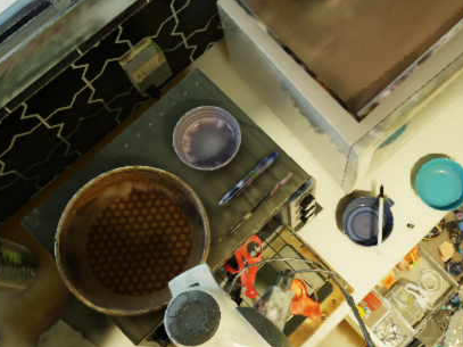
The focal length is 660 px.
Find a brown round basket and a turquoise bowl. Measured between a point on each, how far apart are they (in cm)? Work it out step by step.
Brown round basket: at (97, 233), depth ≈ 112.4 cm
Turquoise bowl: at (449, 191), depth ≈ 143.5 cm
Difference in the image plane ≈ 66.2 cm
Depth difference = 143.5 - 112.4 = 31.1 cm
Distance = √(difference in the image plane² + depth difference²) = √(66.2² + 31.1²) = 73.1 cm
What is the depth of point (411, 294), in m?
1.577
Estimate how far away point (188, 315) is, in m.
0.807
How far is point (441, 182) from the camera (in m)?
1.440
